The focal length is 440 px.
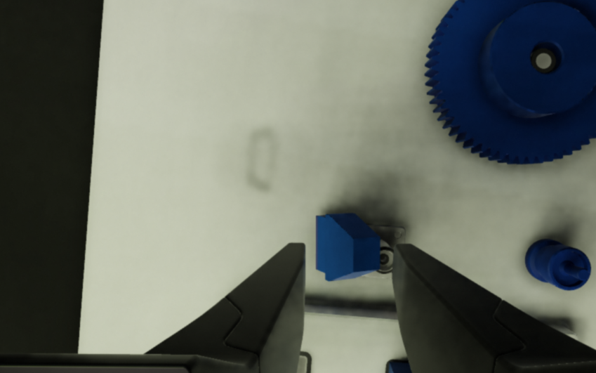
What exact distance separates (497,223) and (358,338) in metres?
0.061

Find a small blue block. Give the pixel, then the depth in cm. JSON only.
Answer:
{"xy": [340, 247], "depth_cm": 13.3}

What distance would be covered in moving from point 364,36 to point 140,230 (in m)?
0.102

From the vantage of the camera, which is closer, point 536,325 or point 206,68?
point 536,325

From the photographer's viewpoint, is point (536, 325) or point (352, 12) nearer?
point (536, 325)

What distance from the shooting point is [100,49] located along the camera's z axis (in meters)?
0.161

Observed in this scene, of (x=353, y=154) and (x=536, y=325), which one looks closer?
(x=536, y=325)

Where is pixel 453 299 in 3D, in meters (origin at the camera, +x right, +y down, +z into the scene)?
(0.027, 0.019, 0.075)

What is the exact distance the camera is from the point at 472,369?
65 mm

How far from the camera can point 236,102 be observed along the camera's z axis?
0.153 meters

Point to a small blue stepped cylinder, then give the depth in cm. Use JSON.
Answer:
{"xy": [539, 258], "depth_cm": 14.3}

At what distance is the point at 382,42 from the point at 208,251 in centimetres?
9.3

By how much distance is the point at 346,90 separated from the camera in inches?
5.94

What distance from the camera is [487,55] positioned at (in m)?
0.130

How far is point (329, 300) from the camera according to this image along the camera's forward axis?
0.154 meters

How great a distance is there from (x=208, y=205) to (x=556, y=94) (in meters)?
0.115

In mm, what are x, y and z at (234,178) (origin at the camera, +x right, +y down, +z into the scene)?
(-22, -3, 154)

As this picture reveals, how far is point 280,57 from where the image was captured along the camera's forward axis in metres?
0.152

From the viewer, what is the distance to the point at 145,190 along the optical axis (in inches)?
6.12
